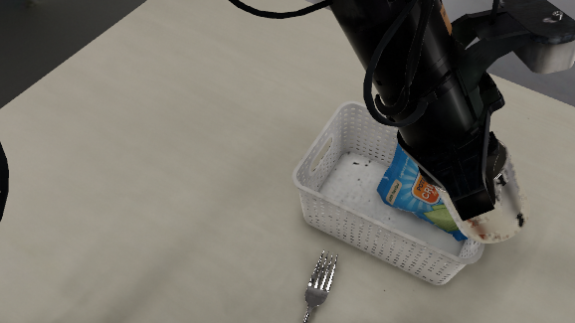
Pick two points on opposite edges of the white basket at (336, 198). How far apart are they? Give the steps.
Physical size: about 22.3 cm
Edge pixels: (311, 145), (474, 262)
Size in the image = sqrt((474 - 311)^2 + (262 - 145)^2) = 201 px
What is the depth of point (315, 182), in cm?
56.6
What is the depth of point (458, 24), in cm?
28.4
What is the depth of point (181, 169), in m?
0.606
